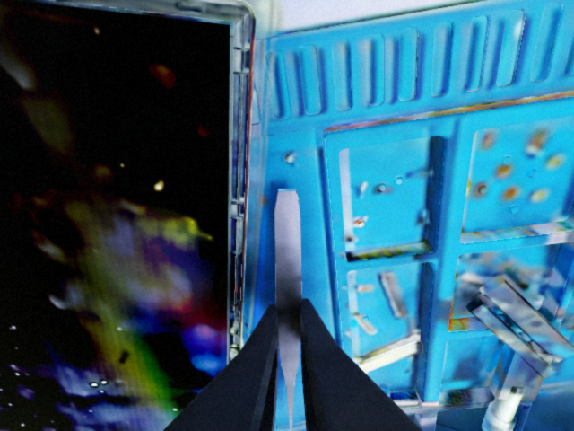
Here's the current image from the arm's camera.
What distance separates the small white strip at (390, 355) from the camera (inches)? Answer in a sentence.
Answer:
Its depth is about 5.1 in.
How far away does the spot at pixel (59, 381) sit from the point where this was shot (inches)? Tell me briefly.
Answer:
5.0 in, roughly.
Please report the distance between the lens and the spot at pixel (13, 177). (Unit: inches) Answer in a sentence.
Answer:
The camera is 3.4 in from the spot at pixel (13, 177).
